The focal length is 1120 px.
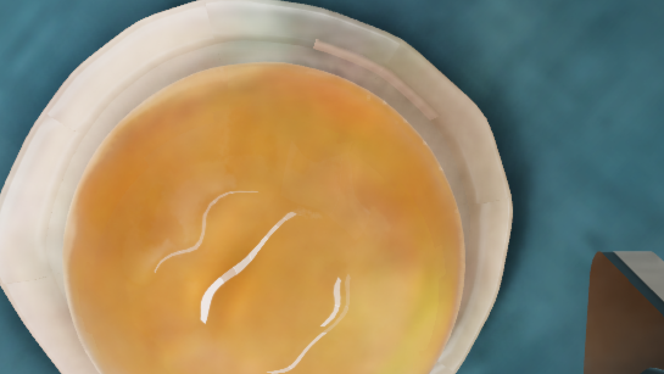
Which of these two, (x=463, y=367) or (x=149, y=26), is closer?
(x=149, y=26)

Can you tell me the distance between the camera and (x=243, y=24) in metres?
0.199

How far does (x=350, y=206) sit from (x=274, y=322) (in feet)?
0.071

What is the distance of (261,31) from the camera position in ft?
0.656

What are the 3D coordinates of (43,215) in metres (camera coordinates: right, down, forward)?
(-0.054, 0.005, 0.207)

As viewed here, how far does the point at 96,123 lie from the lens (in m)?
0.205

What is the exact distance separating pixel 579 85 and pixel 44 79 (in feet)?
0.333

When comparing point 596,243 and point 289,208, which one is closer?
point 289,208

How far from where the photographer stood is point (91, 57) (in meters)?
0.200

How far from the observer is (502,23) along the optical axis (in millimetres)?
211

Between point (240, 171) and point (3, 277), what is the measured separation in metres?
0.062

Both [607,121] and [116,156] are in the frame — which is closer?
[116,156]

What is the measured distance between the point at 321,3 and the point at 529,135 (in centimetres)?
4.7

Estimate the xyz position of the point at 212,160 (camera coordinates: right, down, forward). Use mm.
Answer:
(-19, -4, 175)

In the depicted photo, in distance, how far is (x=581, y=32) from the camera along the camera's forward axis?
0.212m

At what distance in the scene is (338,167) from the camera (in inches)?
6.96

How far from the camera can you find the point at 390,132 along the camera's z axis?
0.610 feet
